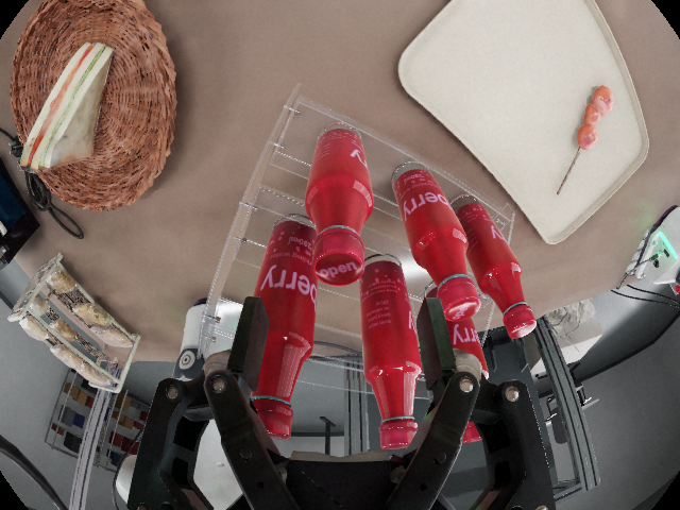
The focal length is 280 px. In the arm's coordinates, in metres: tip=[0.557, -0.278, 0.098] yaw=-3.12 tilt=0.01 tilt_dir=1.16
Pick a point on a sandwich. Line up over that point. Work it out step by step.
Sandwich: pixel (61, 108)
Where the gripper would land: (344, 271)
Gap right in the picture ≈ -0.280 m
Gap up in the picture ≈ 0.111 m
Picture right, in the arm's axes = (cos(yaw), sin(yaw)) = (cos(-3.12), sin(-3.12)) = (-1.000, -0.022)
Picture up, in the arm's axes = (-sin(yaw), cos(yaw)) = (0.022, -1.000)
Move = gap right × picture right + gap up × picture up = -0.280 × (-1.000, -0.022) + 0.111 × (0.022, -1.000) = (0.282, -0.105) m
Target = tip + move = (0.557, -0.278) + (0.282, -0.105) = (0.839, -0.383) m
Length of the move = √(0.282² + (-0.105)²) = 0.301 m
Lined up to begin with (within 0.02 m)? 0.301 ≥ 0.02, so no
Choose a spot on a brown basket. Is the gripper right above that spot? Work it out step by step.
Brown basket: pixel (125, 188)
Where the gripper would land: (344, 271)
Gap right in the picture ≈ -0.263 m
Gap up in the picture ≈ -0.014 m (measured in the arm's xy plane; from this camera angle, the point appears above the landing spot)
Picture right, in the arm's axes = (cos(yaw), sin(yaw)) = (cos(-3.12), sin(-3.12)) = (-1.000, -0.022)
Picture up, in the arm's axes = (-sin(yaw), cos(yaw)) = (0.022, -1.000)
Move = gap right × picture right + gap up × picture up = -0.263 × (-1.000, -0.022) + (-0.014) × (0.022, -1.000) = (0.263, 0.020) m
Target = tip + move = (0.557, -0.278) + (0.263, 0.020) = (0.820, -0.258) m
Length of the move = √(0.263² + 0.020²) = 0.264 m
Lined up (within 0.02 m)? 0.264 ≥ 0.02, so no
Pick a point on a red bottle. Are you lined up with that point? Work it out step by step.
Red bottle: pixel (389, 291)
Where the gripper would land: (344, 271)
Gap right in the picture ≈ 0.043 m
Gap up in the picture ≈ -0.088 m
Picture right, in the arm's axes = (cos(yaw), sin(yaw)) = (cos(-3.12), sin(-3.12)) = (-1.000, -0.022)
Picture up, in the arm's axes = (-sin(yaw), cos(yaw)) = (0.022, -1.000)
Move = gap right × picture right + gap up × picture up = 0.043 × (-1.000, -0.022) + (-0.088) × (0.022, -1.000) = (-0.045, 0.087) m
Target = tip + move = (0.557, -0.278) + (-0.045, 0.087) = (0.512, -0.191) m
Length of the move = √((-0.045)² + 0.087²) = 0.098 m
Lined up (within 0.02 m)? 0.098 ≥ 0.02, so no
